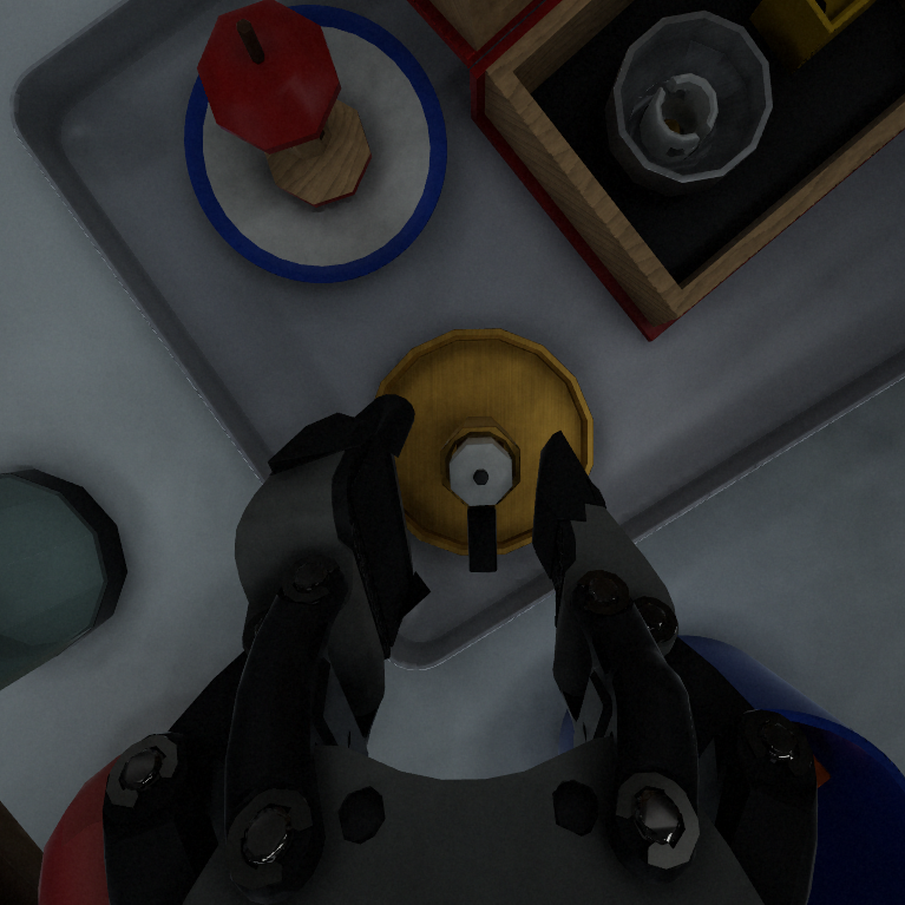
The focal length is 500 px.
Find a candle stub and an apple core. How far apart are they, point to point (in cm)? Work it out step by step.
Candle stub: at (480, 472), depth: about 12.3 cm
Apple core: at (295, 117), depth: about 14.4 cm
Gap across the image: about 11.5 cm
Depth gap = 14.4 - 12.3 = 2.1 cm
Total distance = sqrt(gap across the image^2 + depth gap^2) = sqrt(11.5^2 + 2.1^2) = 11.7 cm
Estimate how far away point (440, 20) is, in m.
0.168
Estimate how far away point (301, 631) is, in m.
0.071
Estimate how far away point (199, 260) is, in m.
0.206
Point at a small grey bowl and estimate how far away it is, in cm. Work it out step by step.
Location: (673, 53)
Edge pixels: (617, 74), (762, 134)
Apparent size = sqrt((762 - 617)^2 + (134 - 74)^2) = 157 px
Real size: about 5.4 cm
Depth = focal length * real size / apparent size = 500 * 5.4 / 157 = 17.2 cm
